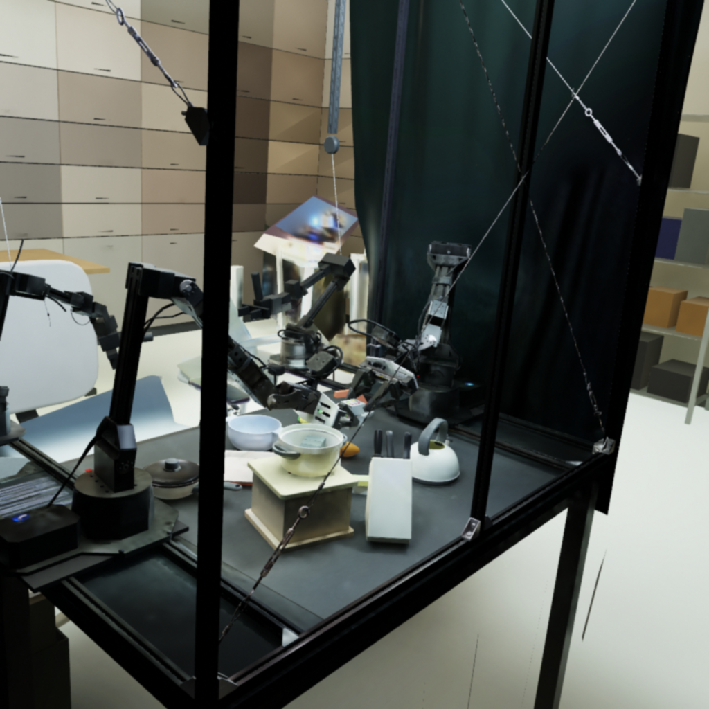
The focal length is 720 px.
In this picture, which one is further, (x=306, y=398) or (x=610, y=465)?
(x=610, y=465)

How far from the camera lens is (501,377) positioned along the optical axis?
48.06 inches

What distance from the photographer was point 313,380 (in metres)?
1.420

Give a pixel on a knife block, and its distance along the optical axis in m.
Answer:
[390,484], 1.275 m

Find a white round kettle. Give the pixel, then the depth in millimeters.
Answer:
(432, 462), 1506 millimeters

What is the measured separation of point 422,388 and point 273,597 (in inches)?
33.70

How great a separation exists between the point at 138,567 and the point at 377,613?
1.274 feet

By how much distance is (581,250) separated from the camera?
67.44 inches

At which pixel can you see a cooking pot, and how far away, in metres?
(294, 459), 1.241 metres

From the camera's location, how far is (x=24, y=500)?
1.324m

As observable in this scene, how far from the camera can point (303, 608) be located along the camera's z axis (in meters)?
1.075

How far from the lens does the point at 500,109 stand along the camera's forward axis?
183.0 cm

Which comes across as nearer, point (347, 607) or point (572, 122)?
point (347, 607)

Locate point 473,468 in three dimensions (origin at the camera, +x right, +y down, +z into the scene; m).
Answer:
(0.269, 0.256, 1.616)

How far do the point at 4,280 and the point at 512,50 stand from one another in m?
1.305

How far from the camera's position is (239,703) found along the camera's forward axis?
884mm

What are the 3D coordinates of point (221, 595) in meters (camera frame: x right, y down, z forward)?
(-0.200, 0.364, 1.086)

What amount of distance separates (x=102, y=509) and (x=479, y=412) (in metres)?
1.080

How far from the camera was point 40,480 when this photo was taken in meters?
1.406

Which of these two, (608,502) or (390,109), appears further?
(390,109)
